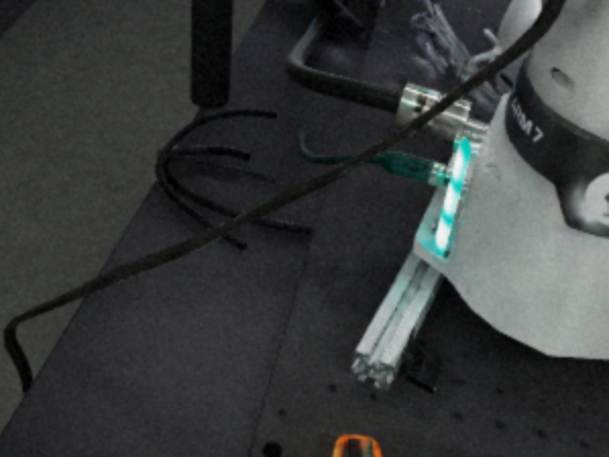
**Question:** Depth estimate for pixel column 561, row 409, please. Measure in inches.
**Answer:** about 20.1in

**Question:** Identify the one closer to the camera: pixel column 502, row 453 or pixel column 381, row 119.
**Answer:** pixel column 502, row 453

**Question:** Can you tell how far pixel column 349, row 82 is from the camera in inches?
**Answer:** about 22.0in

